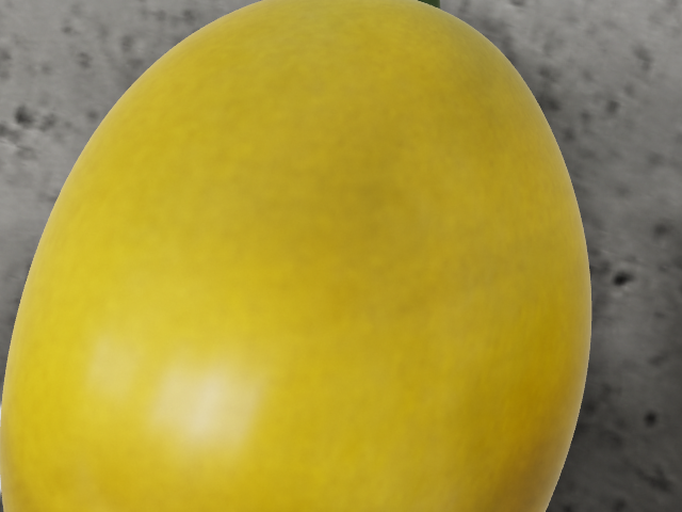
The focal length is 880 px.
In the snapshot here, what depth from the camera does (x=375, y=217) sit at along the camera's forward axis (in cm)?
7.7

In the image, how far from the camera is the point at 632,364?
0.134 meters

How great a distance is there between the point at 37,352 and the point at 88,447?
1.1 centimetres

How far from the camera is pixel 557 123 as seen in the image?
137mm

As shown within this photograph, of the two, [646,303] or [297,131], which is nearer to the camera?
[297,131]

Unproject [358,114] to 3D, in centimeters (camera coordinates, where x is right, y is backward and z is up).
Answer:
(0.2, -7.9, 1.3)

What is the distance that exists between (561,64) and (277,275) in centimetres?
8.2

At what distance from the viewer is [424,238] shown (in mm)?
78

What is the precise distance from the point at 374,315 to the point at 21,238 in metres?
0.082

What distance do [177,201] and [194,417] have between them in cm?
1.9

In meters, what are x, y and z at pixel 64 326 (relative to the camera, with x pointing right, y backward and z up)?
(-0.024, -0.078, -0.006)

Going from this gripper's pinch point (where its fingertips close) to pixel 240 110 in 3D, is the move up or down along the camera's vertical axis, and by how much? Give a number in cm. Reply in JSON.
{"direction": "up", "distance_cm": 2.1}

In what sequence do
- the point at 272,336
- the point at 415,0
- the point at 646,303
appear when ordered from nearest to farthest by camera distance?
the point at 272,336 < the point at 415,0 < the point at 646,303

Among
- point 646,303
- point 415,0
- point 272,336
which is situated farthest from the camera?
point 646,303

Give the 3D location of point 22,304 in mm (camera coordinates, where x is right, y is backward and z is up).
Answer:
(-31, -87, -5)

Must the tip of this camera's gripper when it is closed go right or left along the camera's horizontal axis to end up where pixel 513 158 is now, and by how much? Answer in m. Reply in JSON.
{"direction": "right", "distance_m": 0.023}

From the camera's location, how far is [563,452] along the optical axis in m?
0.095

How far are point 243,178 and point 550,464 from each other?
44mm

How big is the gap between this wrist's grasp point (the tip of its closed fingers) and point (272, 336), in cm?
2.7

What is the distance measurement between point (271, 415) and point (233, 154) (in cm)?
2.3

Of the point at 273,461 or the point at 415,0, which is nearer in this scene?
the point at 273,461

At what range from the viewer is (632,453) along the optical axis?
5.25 inches

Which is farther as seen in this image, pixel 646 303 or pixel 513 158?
pixel 646 303

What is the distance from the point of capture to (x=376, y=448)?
0.077 meters

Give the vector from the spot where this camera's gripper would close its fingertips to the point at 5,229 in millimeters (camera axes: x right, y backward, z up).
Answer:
(-47, -38, 12)

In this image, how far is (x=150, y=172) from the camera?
7.9 cm

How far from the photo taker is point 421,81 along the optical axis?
8.3cm
